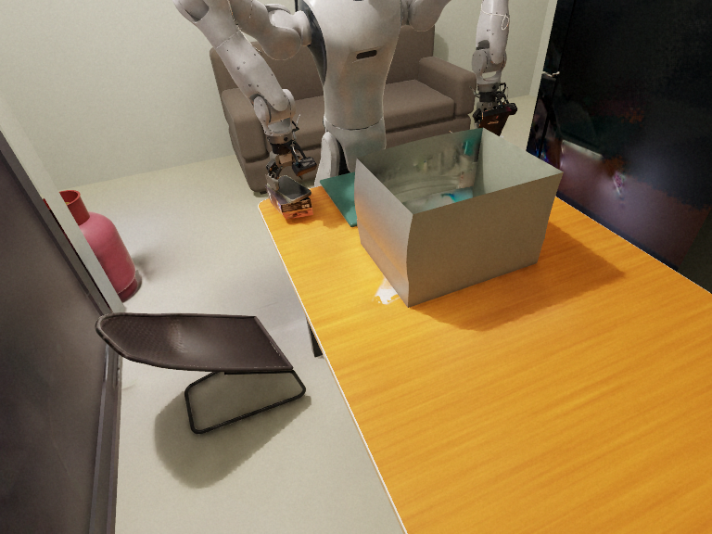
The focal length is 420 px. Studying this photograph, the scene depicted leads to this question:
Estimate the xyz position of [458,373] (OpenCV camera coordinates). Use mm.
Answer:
(214, 222, 872)

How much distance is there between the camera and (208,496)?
1.45m

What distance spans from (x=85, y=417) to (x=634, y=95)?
1958 mm

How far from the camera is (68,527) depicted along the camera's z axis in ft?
3.84

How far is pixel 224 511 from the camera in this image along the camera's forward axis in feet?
4.61

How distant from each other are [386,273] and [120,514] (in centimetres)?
124.5

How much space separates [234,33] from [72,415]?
4.230ft

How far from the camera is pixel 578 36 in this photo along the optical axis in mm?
1166

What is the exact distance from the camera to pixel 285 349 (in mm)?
1929

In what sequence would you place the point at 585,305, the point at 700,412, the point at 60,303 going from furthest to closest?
1. the point at 60,303
2. the point at 585,305
3. the point at 700,412

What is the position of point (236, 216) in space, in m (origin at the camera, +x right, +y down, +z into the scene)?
(-0.809, -0.343, 2.833)

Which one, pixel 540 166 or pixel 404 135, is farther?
pixel 404 135

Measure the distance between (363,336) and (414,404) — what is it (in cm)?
20.2

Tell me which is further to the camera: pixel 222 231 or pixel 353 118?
pixel 222 231

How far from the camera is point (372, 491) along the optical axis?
4.692 ft

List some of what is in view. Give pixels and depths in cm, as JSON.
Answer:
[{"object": "dark brown chair", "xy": [154, 345], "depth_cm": 141.9}, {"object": "gray container", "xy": [410, 202], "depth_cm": 129.0}]

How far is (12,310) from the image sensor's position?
1210 mm

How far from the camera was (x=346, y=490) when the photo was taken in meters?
1.44
